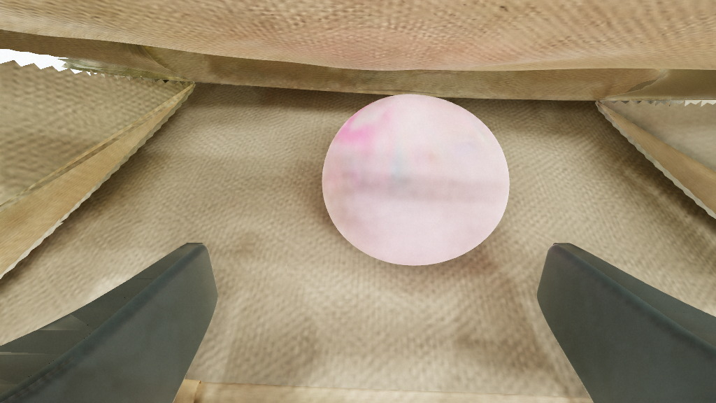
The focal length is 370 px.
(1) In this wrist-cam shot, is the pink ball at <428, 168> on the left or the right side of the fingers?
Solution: Right.
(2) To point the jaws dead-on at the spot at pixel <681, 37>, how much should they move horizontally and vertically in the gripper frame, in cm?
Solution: 7.7 cm to the right, 6.4 cm up.
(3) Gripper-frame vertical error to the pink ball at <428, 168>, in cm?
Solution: 2.9 cm up.
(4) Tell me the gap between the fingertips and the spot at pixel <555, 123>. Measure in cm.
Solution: ~15.3 cm.
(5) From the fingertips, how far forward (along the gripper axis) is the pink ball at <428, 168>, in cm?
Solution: ~1.0 cm.
